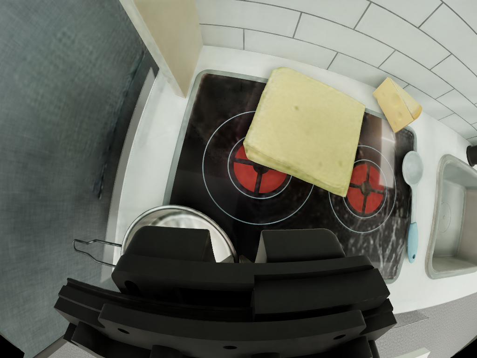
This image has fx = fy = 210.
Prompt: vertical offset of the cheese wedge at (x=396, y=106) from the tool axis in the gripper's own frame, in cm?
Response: up 11.6

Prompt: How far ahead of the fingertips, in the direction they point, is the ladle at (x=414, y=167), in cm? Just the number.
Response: 6.6

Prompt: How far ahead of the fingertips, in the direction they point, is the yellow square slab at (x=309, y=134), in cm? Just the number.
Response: 7.7

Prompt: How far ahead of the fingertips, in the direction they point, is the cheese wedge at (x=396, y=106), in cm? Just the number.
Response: 8.6

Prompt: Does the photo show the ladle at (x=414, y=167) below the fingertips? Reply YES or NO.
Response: NO

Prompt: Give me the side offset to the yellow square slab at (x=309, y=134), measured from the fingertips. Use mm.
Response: right 68

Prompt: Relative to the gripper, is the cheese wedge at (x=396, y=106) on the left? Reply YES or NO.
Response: NO

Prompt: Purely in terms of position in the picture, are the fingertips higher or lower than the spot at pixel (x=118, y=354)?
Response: higher

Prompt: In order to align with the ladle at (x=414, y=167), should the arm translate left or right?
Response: right

